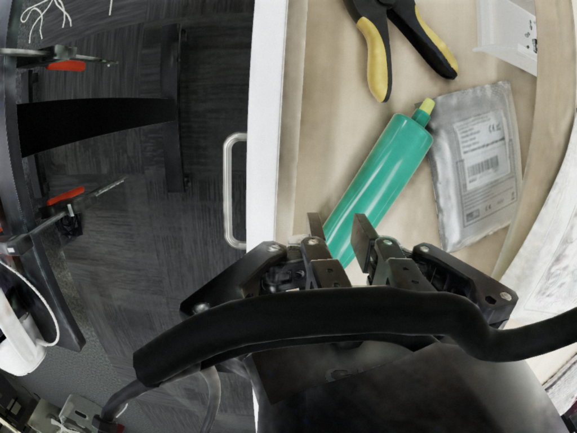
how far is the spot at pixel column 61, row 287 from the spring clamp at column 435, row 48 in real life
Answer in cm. 189.5 centimetres
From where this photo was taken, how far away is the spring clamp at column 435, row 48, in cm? 18.1 centimetres
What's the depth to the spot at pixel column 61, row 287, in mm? 1182 millimetres
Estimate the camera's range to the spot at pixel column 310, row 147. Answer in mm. 249 millimetres
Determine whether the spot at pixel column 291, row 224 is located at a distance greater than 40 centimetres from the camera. no
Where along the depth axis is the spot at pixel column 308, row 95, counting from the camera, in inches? 9.1 inches
